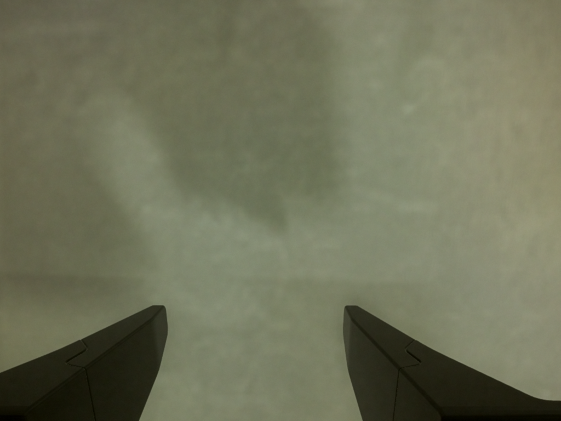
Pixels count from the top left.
Estimate the camera's range to pixel column 367, row 338. Round it. Reply in plain English.

Pixel column 367, row 338 sits about 13 centimeters away.

distance camera pixel column 70, row 389
Round it. Reply in plain English.

Estimated at 10 centimeters.

Give the depth of pixel column 67, row 373 relative to the camera. Round it. Reply in plain English.

Its depth is about 10 centimeters.

Quick one: depth of pixel column 116, row 413? Round it. Reply in plain English.

Its depth is about 12 centimeters.

What's the camera's distance to pixel column 29, row 379? Round it. Reply in plain English.

The camera is 10 centimeters from pixel column 29, row 379.

